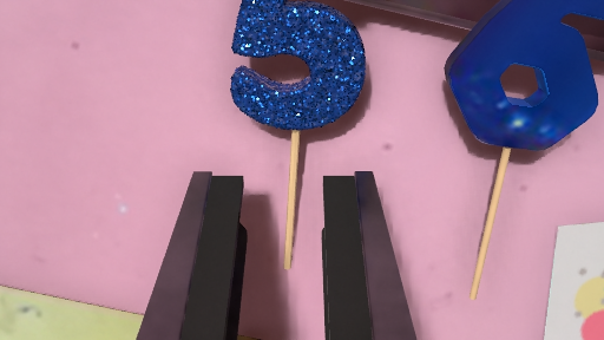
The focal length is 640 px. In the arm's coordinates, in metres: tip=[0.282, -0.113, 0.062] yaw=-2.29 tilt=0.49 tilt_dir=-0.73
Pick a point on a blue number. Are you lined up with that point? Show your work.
Blue number: at (563, 74)
Spot straight below the gripper: (286, 191)
Gap right in the picture ≈ 0.067 m
Gap up in the picture ≈ 0.032 m
Picture right, in the arm's axes = (cos(yaw), sin(yaw)) = (cos(-2.29), sin(-2.29)) = (-0.659, -0.752)
Picture up, in the arm's axes = (-sin(yaw), cos(yaw)) = (0.752, -0.659)
Move = gap right × picture right + gap up × picture up = 0.067 × (-0.659, -0.752) + 0.032 × (0.752, -0.659) = (-0.020, -0.071) m
New position = tip + move = (0.282, -0.113) + (-0.020, -0.071) = (0.262, -0.184) m
Distance to move = √((-0.020)² + (-0.071)²) = 0.074 m
Lined up (within 0.02 m)? 0.074 ≥ 0.02, so no
